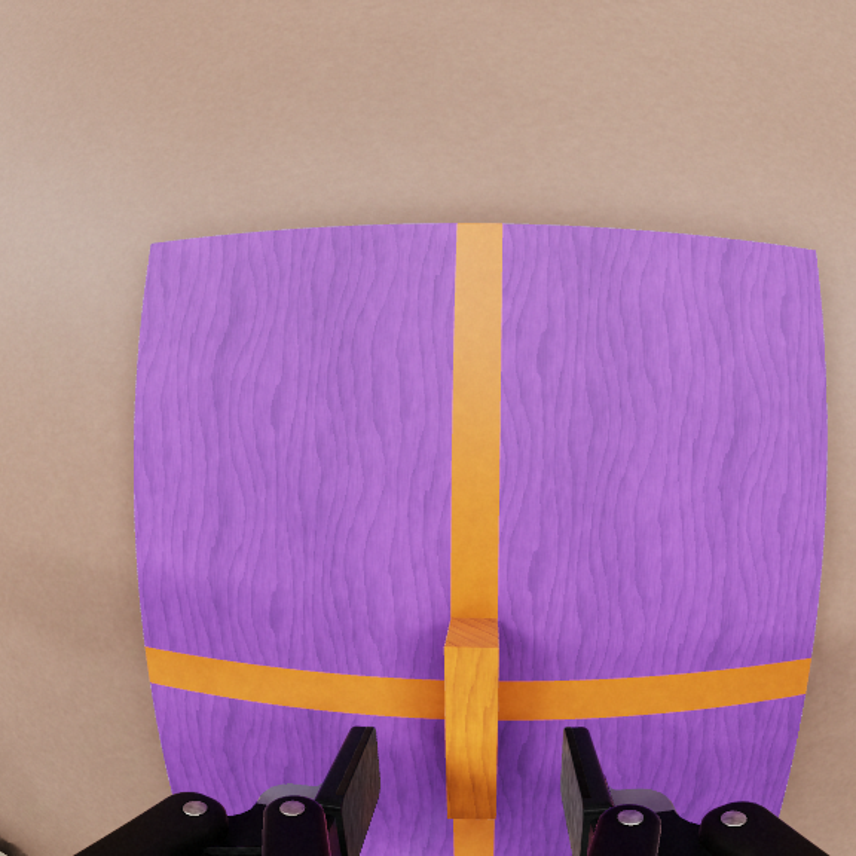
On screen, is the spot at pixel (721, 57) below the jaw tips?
no
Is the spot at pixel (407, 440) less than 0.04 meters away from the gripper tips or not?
no
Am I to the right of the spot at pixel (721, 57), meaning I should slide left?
no
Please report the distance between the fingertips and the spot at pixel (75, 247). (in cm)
24.2 centimeters
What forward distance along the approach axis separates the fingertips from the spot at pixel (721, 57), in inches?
2.0 inches
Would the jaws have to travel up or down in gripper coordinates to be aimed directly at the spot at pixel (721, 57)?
up
